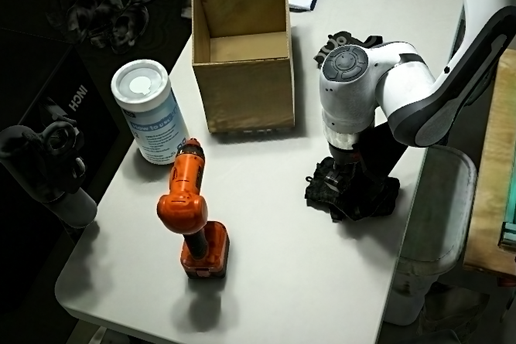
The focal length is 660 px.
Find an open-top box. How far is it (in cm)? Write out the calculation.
Position in the image: (228, 88)
Edge pixels: (192, 53), (291, 51)
Span in the image = √((291 − 192)² + (53 − 51)²) = 99 px
True span ≈ 19.5 cm
Distance from the camera = focal length × true span / span in the image = 660 × 19.5 / 99 = 130.0 cm
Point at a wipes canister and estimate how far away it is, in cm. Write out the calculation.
Position in the image: (154, 135)
Edge pixels: (135, 139), (183, 120)
Span in the image = √((183 − 135)² + (139 − 120)²) = 52 px
True span ≈ 10.5 cm
Distance from the camera = focal length × true span / span in the image = 660 × 10.5 / 52 = 133.3 cm
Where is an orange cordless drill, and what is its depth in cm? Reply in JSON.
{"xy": [201, 258], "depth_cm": 117.1}
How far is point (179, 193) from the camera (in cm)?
104.8
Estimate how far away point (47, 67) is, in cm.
206.8
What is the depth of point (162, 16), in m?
2.867
